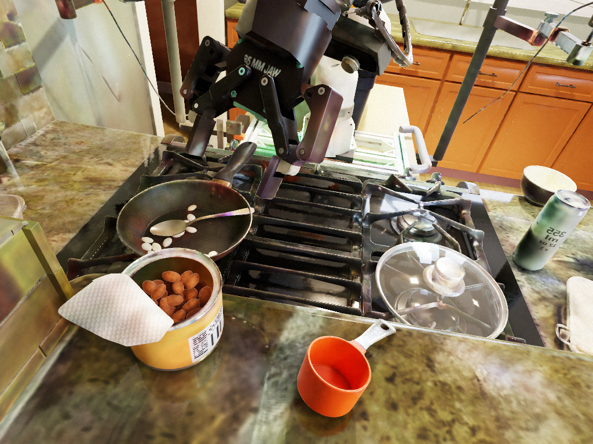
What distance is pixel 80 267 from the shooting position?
53.2 cm

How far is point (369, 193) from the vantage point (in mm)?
770

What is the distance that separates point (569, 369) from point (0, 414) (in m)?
0.481

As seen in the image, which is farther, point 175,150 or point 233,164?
point 175,150

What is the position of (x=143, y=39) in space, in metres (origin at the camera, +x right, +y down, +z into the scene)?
(-0.547, -0.655, 1.295)

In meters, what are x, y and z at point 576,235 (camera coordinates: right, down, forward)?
(0.612, 0.030, 0.790)

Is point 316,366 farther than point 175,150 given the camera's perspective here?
No

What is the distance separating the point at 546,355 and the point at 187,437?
1.101 ft

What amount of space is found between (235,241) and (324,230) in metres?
0.162

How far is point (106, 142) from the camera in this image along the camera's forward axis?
88.7 cm

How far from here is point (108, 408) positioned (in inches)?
10.91

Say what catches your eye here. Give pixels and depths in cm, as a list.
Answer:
- orange can [167, 344]: 27.6 cm
- stove grate [392, 182]: 80.2 cm
- orange scoop [332, 391]: 26.1 cm
- drink can [536, 253]: 66.1 cm

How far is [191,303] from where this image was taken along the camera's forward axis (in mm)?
301

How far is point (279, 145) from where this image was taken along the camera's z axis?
292 millimetres

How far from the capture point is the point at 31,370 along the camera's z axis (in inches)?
11.25

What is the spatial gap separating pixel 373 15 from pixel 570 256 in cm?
70.3

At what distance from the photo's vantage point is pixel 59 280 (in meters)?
0.292

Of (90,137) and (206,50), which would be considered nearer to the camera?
(206,50)
